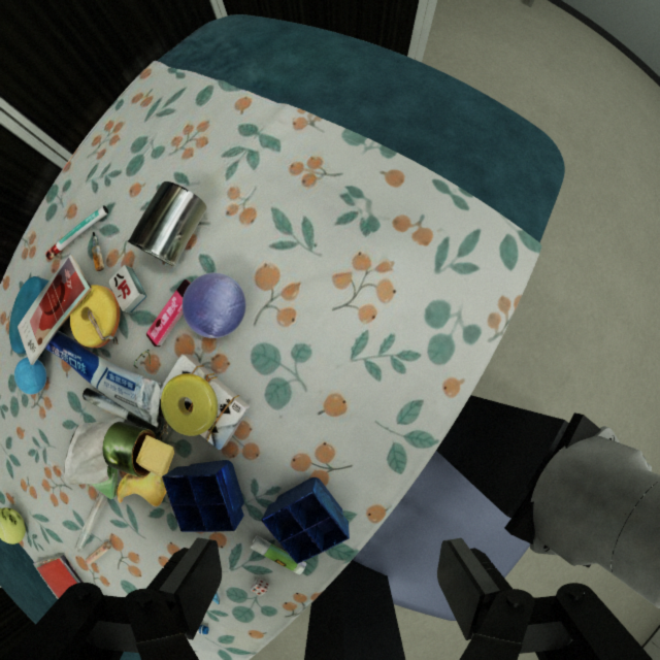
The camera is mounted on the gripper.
Is the yellow cube block @ (161, 452) still farther away than 50cm along the line the tool tip is pointing? (Y/N)
=> N
Is the toothpaste tube @ (106, 373) still farther away than 11cm along the line the tool tip is pointing? (Y/N)
=> Y
Is point (36, 344) still farther away than 11cm along the line the tool tip is pointing? (Y/N)
=> Y
Is point (476, 253) still farther away than 10cm along the line the tool tip is pointing? (Y/N)
=> Y
Is point (305, 317) still farther away than 50cm along the line the tool tip is pointing? (Y/N)
=> N
Where's the toothpaste tube @ (106, 373) relative to the claw, left or right?
=> left
To aim at point (36, 344), where should the TCP go, across and up or down?
=> left: 38.7cm and up: 8.3cm
Am I to the right of the yellow cube block @ (161, 452), meaning I should slide left? (Y/N)
=> Y
